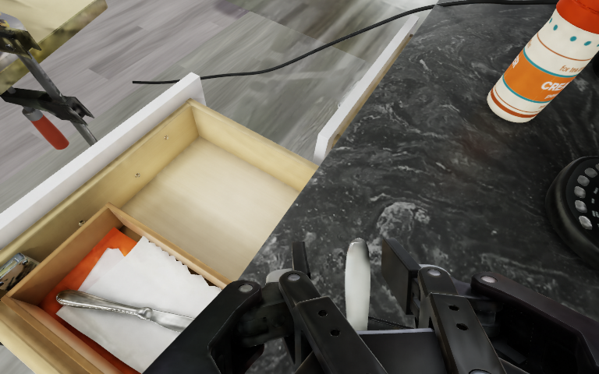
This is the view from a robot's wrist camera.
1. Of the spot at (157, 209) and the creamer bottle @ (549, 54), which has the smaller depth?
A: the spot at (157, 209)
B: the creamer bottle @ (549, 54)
B
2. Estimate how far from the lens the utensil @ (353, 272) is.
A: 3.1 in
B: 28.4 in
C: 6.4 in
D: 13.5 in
C
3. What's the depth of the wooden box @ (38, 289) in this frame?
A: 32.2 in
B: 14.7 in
B
